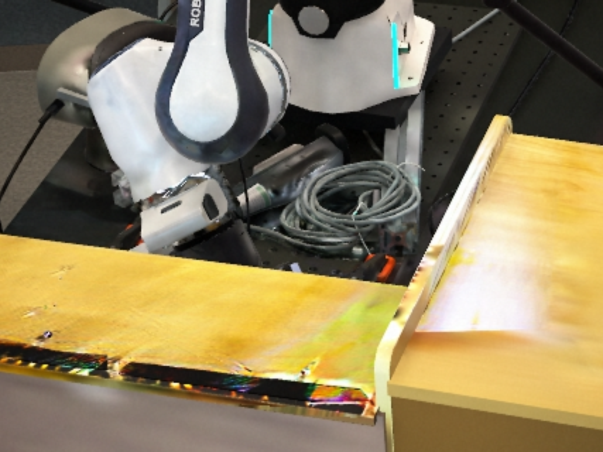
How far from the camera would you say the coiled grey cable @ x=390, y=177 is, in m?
About 2.59 m

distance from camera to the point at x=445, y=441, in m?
About 1.90 m

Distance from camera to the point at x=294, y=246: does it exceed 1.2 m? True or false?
True

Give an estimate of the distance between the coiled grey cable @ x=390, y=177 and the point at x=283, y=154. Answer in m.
About 0.14 m

